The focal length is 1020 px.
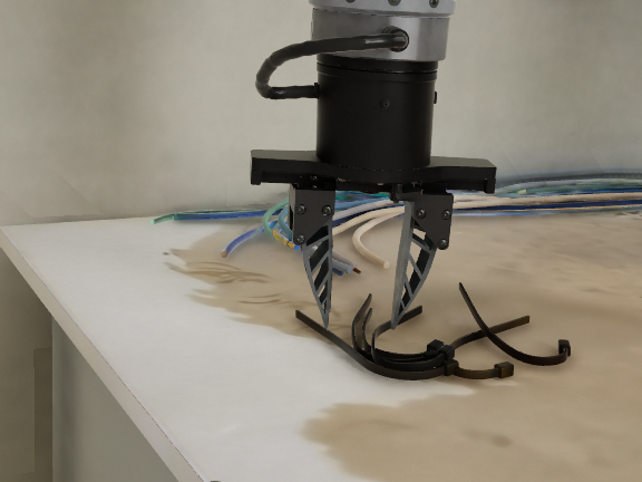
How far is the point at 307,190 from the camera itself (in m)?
0.57

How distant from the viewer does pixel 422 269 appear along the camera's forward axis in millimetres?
606

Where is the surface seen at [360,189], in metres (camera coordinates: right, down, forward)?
(0.022, -0.029, 0.578)

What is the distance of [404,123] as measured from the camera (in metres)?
0.56

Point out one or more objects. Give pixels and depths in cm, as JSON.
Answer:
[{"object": "black zip tie", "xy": [506, 370], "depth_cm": 59.4}]

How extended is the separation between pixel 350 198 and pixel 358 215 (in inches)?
2.08

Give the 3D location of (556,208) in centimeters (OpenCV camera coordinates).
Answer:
(23.4, -3.3, 101.8)

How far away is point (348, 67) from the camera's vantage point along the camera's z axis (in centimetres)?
54.8

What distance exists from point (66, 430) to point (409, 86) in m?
0.42

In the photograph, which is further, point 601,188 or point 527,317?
point 601,188

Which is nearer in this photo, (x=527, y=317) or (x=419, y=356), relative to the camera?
(x=419, y=356)

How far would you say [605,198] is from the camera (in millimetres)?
1049

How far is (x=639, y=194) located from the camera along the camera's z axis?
3.488 feet

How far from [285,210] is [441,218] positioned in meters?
0.32

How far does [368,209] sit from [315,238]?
1.103 ft

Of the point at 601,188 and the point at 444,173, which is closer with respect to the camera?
the point at 444,173

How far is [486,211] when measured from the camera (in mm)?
983

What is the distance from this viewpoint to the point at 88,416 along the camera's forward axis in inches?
28.96
